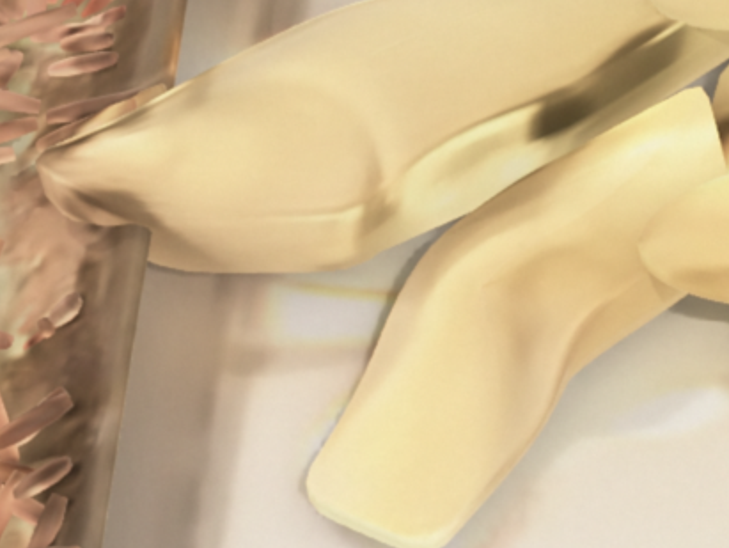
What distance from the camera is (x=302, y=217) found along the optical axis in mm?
647

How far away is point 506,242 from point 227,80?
0.055 m

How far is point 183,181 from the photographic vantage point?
0.648 m

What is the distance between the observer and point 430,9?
0.667 metres

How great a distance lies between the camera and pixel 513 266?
640 mm

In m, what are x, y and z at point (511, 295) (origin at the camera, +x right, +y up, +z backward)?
(0.023, -0.003, -0.637)

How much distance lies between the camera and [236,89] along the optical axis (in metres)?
0.659

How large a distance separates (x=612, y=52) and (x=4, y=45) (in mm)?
103

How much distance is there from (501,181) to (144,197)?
61 mm

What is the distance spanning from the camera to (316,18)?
2.192 ft

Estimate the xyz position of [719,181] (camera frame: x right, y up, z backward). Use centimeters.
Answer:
(5.7, 1.5, -64.4)

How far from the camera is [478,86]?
65.3 cm

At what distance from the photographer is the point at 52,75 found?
68.3cm

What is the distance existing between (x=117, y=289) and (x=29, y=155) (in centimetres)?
4.4

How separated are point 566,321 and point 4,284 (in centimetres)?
9.2

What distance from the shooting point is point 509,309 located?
2.091ft

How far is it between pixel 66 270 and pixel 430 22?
7.3cm

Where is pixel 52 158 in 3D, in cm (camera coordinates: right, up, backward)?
(-5.0, 1.8, -64.7)
